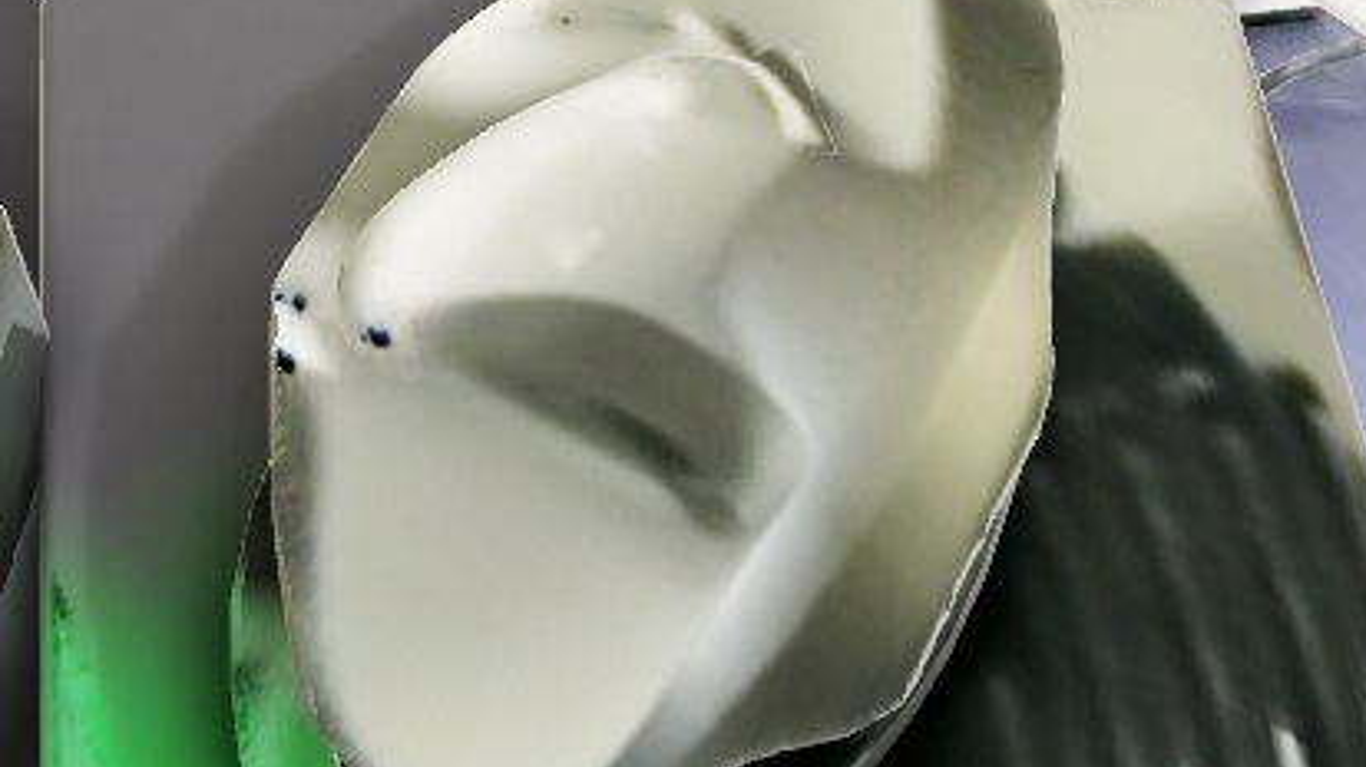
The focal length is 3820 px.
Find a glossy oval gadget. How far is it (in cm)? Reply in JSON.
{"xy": [593, 543], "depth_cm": 38.7}
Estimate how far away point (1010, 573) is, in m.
0.429
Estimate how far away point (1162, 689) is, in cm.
42.2
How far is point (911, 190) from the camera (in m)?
0.412
